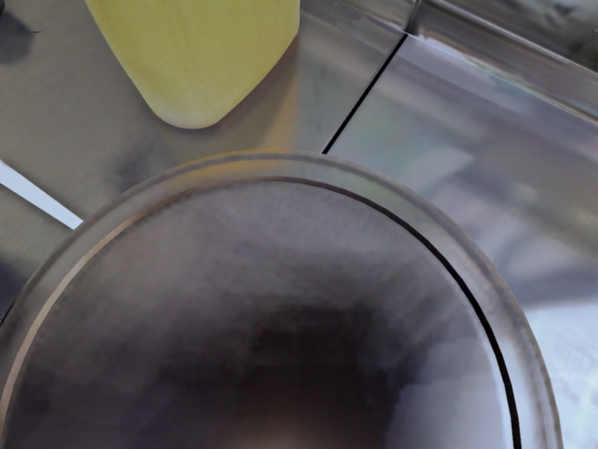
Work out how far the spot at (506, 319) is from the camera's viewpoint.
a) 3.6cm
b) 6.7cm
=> a
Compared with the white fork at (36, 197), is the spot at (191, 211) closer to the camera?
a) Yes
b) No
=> a
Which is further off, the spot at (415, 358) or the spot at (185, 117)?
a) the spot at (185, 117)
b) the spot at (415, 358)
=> a
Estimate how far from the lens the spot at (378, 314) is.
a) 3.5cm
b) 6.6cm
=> a
